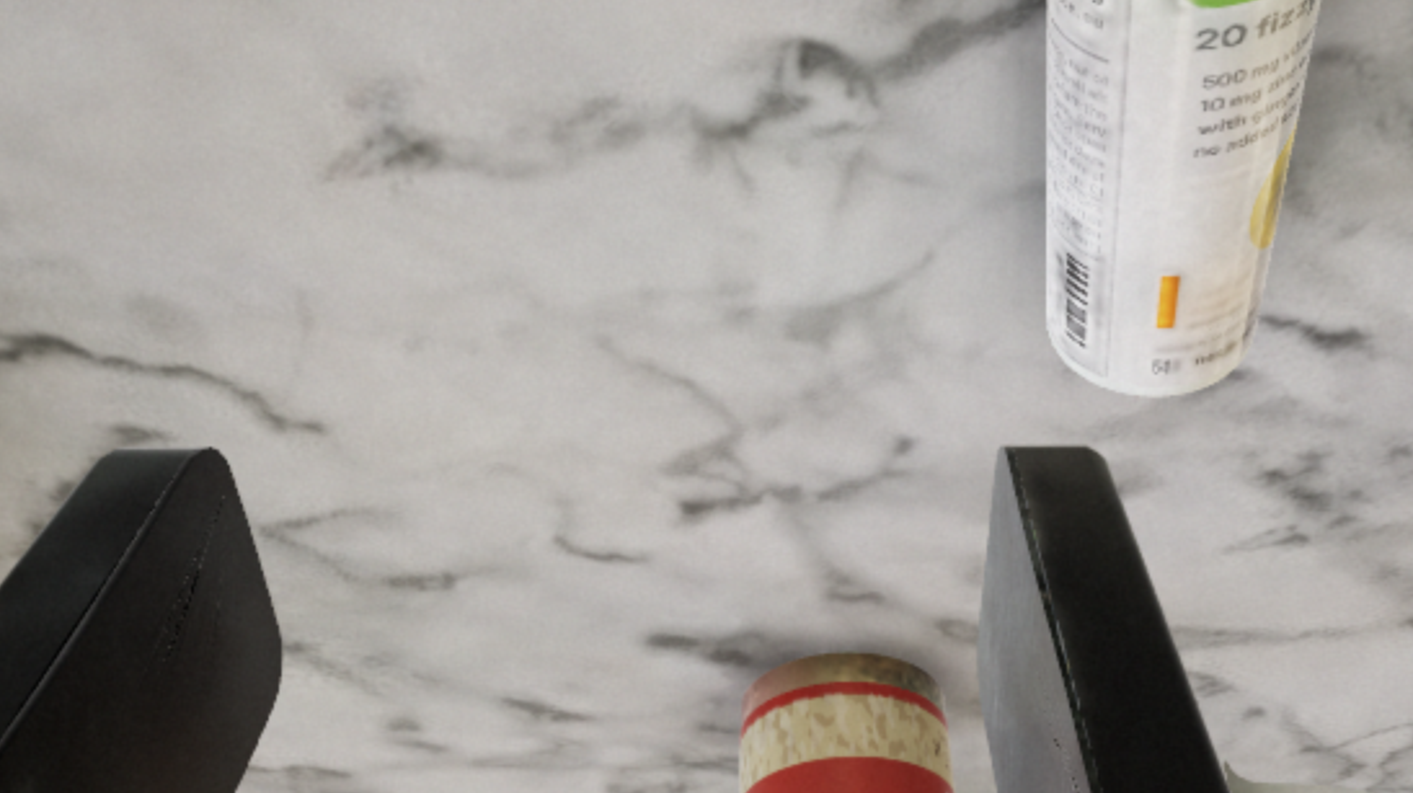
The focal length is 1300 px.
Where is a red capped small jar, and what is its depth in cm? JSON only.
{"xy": [884, 755], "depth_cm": 25.3}
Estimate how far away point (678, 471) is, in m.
0.225
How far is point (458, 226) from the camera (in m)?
0.183
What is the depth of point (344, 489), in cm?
22.6
